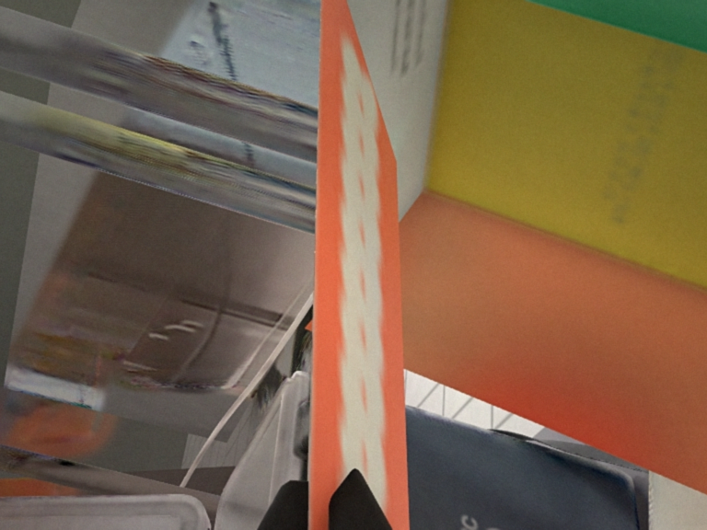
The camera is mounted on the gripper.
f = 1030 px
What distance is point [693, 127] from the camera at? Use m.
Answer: 0.201 metres
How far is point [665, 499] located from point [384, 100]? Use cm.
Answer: 27.8 centimetres
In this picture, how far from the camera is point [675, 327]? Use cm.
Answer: 22.4 centimetres
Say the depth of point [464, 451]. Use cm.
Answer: 82.5 centimetres
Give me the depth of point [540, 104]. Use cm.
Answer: 21.2 centimetres
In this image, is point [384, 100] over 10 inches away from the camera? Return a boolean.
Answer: false
